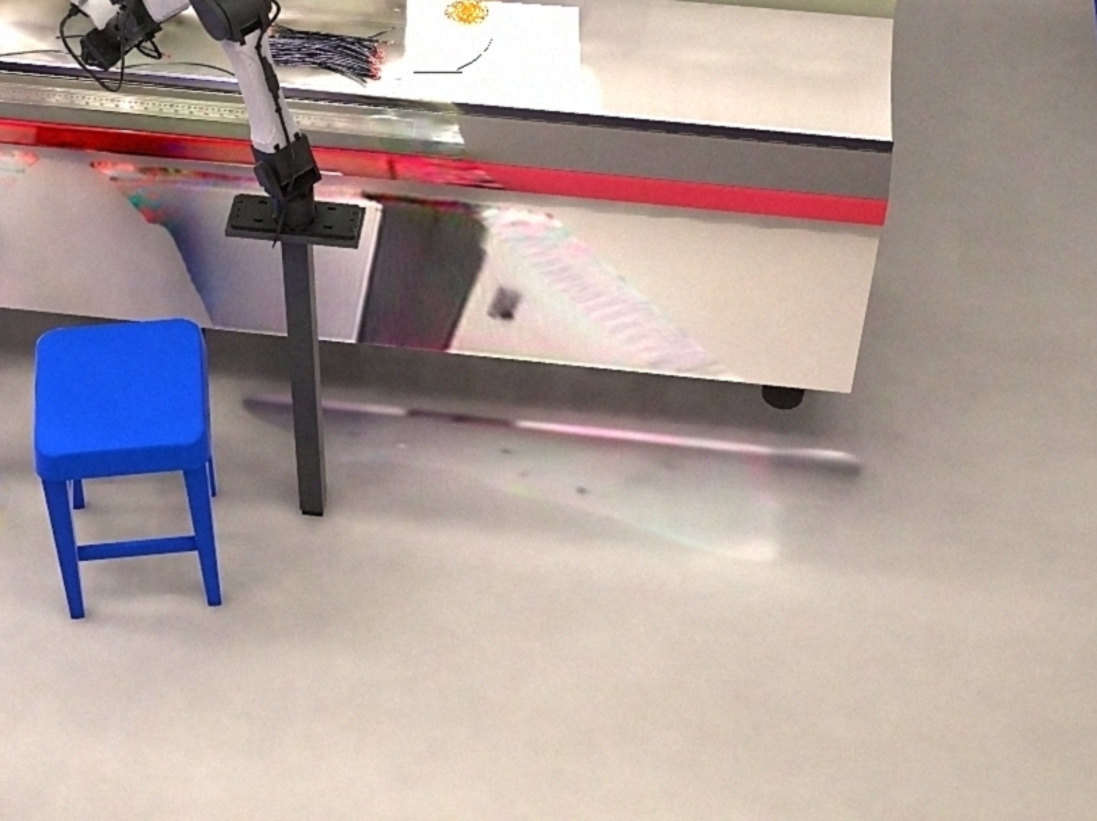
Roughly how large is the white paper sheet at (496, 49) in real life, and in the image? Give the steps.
True size ~ 29.7 cm
Opposite edges: (405, 43), (579, 55)
Apparent size = sqrt((579 - 405)**2 + (55 - 43)**2) = 174 px
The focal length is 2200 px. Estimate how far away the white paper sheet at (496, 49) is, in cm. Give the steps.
Depth = focal length * true size / apparent size = 2200 * 29.7 / 174 = 375.5 cm
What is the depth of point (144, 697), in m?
3.691
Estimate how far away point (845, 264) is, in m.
3.695
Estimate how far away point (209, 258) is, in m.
3.885
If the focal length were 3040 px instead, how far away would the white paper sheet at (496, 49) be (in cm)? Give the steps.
Depth = focal length * true size / apparent size = 3040 * 29.7 / 174 = 518.9 cm
